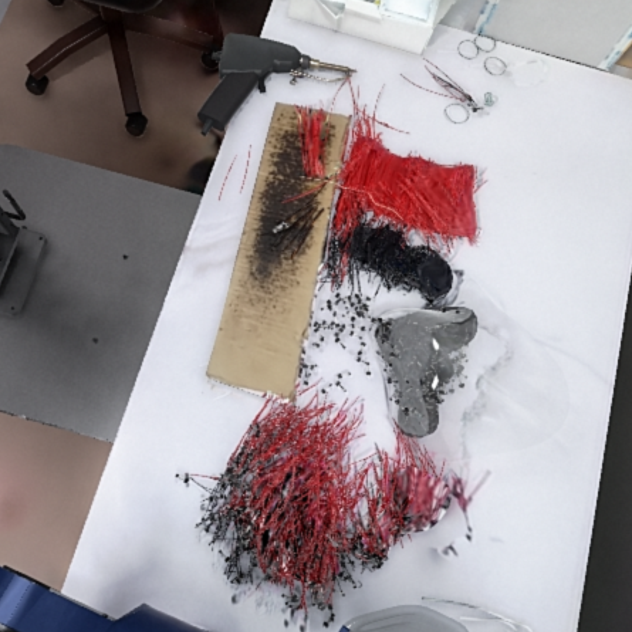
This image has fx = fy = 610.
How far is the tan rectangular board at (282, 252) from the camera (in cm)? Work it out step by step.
Actual size ~ 11.2 cm
Opposite edges: (240, 244), (323, 261)
Size in the image = sqrt((323 - 240)**2 + (261 - 244)**2) = 85 px
Distance from the camera = focal length * actual size / size in the image = 610 * 11.2 / 85 = 80.4 cm
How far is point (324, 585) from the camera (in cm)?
68.8
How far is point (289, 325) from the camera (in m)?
0.78
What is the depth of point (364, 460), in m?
0.74
